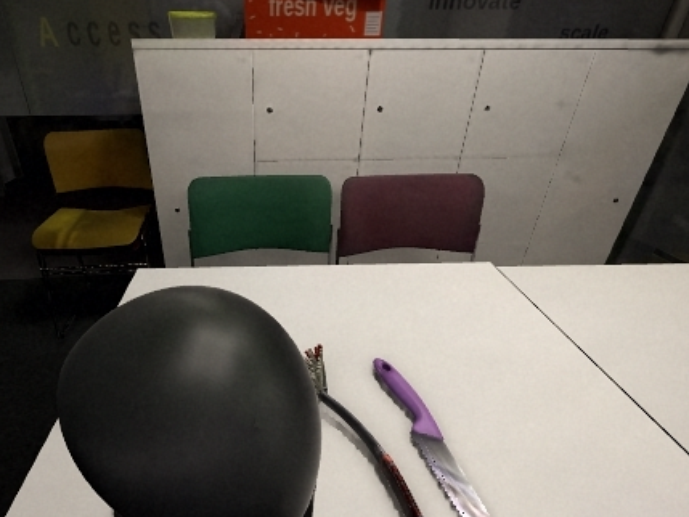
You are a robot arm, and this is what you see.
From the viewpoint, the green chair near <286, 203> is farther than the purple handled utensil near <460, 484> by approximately 0.9 meters.
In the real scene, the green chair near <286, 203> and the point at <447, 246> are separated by 0.6 meters, point to point.
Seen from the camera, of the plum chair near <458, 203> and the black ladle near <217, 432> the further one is the plum chair.
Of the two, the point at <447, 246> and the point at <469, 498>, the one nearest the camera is the point at <469, 498>.
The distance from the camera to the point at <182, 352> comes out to 0.1 meters.
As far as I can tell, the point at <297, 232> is 1.4 meters from the camera.
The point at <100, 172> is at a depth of 1.7 meters.
